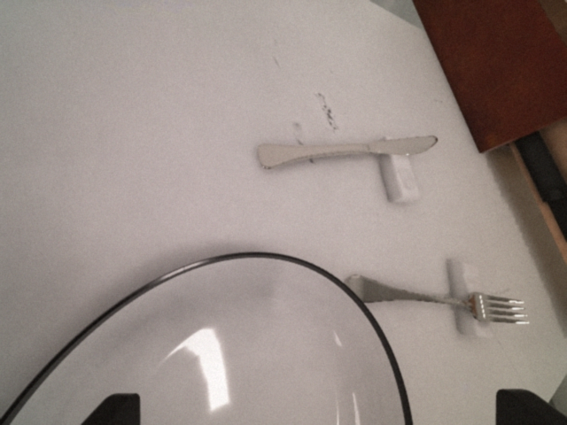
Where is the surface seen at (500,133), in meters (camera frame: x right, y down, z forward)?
(0.339, -0.124, 0.353)

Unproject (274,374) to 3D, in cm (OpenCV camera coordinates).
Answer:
(-0.5, 9.4, 13.0)

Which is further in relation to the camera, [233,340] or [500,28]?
[500,28]

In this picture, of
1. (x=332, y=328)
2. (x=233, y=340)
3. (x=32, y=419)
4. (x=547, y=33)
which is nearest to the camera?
(x=32, y=419)

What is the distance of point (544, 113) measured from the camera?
1.026ft

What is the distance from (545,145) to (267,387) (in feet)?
1.55

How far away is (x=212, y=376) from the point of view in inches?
4.60

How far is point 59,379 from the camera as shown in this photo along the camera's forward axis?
0.08 m

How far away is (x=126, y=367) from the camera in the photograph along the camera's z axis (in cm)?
10.1

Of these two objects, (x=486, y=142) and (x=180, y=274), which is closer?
(x=180, y=274)

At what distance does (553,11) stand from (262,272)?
0.51m

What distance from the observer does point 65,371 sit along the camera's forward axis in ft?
0.26

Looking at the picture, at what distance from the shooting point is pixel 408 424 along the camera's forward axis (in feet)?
0.41

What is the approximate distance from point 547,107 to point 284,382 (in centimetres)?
46.9

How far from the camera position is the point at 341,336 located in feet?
0.48

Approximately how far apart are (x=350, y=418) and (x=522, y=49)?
509 mm

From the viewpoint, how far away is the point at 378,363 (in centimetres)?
13.8
